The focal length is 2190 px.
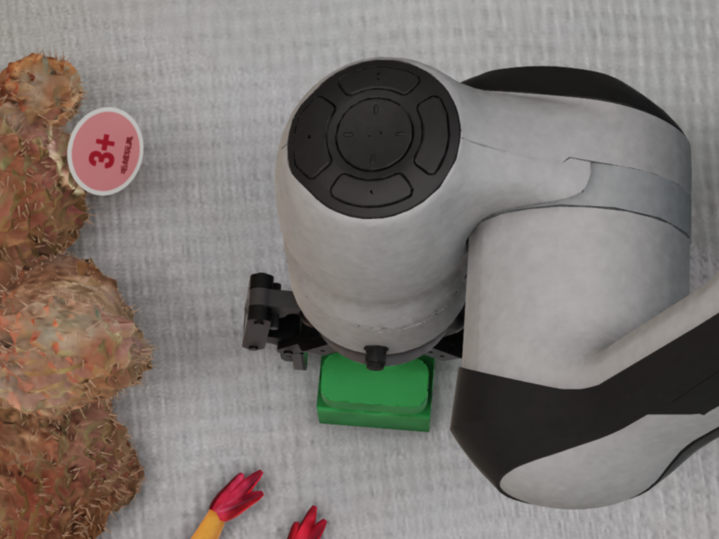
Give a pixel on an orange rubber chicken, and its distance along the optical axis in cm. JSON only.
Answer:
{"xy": [241, 493], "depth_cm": 121.8}

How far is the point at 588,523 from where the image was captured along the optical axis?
1220mm

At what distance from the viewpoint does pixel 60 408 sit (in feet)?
3.60

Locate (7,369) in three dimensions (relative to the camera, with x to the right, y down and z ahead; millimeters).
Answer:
(-175, 49, 1091)

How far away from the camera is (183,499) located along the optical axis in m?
1.23

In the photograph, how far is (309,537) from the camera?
3.973ft

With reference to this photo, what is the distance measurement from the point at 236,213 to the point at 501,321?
405 mm

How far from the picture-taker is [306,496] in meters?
1.23

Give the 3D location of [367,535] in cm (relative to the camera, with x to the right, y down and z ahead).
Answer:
(0.5, 14.8, 122.1)

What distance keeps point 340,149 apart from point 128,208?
42.0 centimetres

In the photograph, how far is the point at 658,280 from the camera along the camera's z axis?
2.956 feet

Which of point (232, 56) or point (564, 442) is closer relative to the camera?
point (564, 442)

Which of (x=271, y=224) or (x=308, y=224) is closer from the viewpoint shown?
(x=308, y=224)

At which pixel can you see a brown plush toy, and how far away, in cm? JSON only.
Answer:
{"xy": [3, 241], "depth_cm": 116.9}

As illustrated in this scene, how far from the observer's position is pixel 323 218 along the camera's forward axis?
2.899 feet

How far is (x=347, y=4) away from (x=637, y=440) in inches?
20.42

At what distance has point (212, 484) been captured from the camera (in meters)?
1.23

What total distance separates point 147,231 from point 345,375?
0.535 feet

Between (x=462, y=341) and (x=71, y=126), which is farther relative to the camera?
(x=71, y=126)
